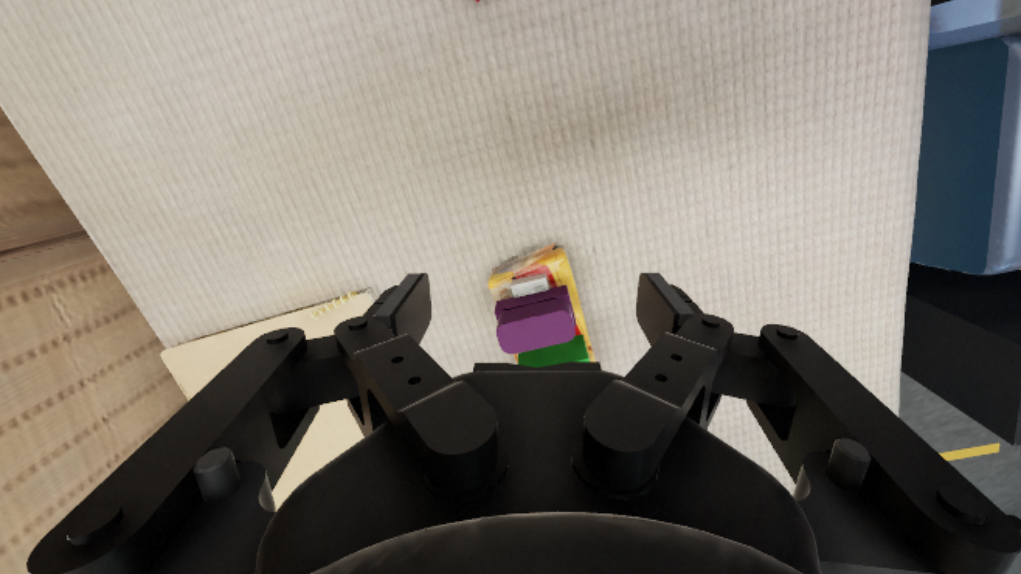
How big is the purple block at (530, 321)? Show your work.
True size ≈ 6.5 cm
Opposite edges: (496, 330), (574, 311)
Size in pixels = √((574 − 496)² + (330 − 311)²) = 80 px
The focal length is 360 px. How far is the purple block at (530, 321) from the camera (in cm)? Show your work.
Distance = focal length × true size / size in pixels = 360 × 6.5 / 80 = 29.2 cm
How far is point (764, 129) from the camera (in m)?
0.308
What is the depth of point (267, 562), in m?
0.049
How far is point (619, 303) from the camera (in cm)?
35.7
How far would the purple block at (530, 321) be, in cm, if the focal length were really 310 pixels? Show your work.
Distance = focal length × true size / size in pixels = 310 × 6.5 / 80 = 25.2 cm
